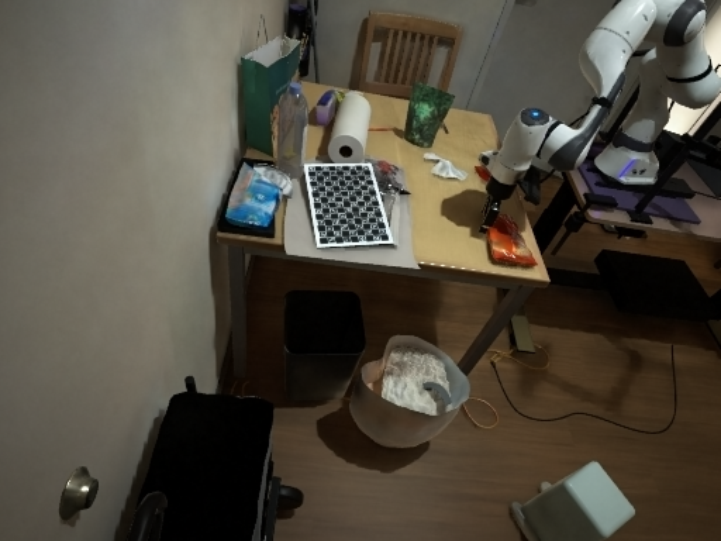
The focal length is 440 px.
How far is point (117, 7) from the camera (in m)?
0.52
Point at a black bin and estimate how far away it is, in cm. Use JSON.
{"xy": [335, 317], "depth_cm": 162.8}
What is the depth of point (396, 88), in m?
2.30
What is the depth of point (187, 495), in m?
0.72
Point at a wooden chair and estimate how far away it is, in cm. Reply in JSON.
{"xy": [397, 28], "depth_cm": 210.8}
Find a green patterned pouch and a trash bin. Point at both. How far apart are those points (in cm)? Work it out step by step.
Green patterned pouch: at (427, 109), depth: about 143.9 cm
Trash bin: at (413, 400), depth: about 132.6 cm
Offset across the image: about 92.5 cm
Depth offset = 143.9 - 132.6 = 11.3 cm
Distance = sqrt(offset across the image^2 + depth offset^2) = sqrt(92.5^2 + 11.3^2) = 93.2 cm
